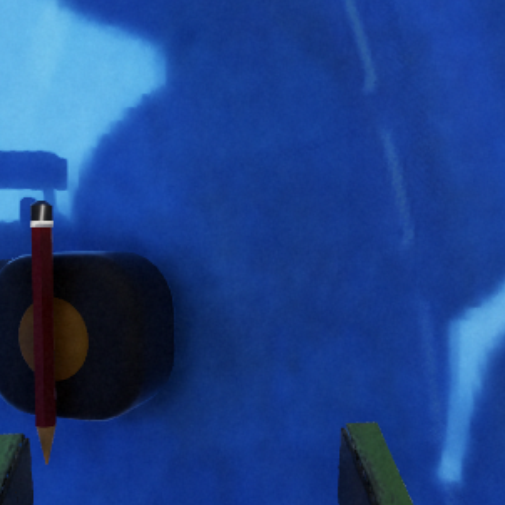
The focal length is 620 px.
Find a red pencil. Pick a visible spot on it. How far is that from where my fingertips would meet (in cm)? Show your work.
Where the fingertips would meet: pixel (186, 445), depth ~ 15.5 cm
Red pencil: pixel (39, 214), depth ~ 21.0 cm
Ahead = object depth - fingertip depth = 21.0 - 15.5 = 5.5 cm
Right of the fingertips ~ -5.3 cm
Down from the fingertips ~ -6.1 cm
Distance = sqrt(ahead**2 + right**2 + down**2) = sqrt(5.5**2 + (-5.3)**2 + (-6.1)**2) = 9.8 cm
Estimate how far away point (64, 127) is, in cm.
25.0
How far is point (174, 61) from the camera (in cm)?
23.1
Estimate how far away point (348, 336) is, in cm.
21.4
